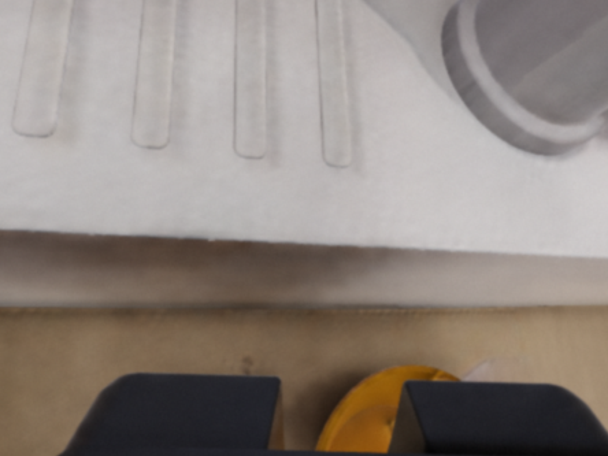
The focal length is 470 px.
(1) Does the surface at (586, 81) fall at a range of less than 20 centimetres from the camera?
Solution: yes
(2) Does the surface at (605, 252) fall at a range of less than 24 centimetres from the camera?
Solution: yes
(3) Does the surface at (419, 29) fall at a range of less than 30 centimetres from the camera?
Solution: yes
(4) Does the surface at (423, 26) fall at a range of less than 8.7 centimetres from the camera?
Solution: no
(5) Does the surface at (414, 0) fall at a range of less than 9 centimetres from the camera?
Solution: no
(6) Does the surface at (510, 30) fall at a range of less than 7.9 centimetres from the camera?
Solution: no
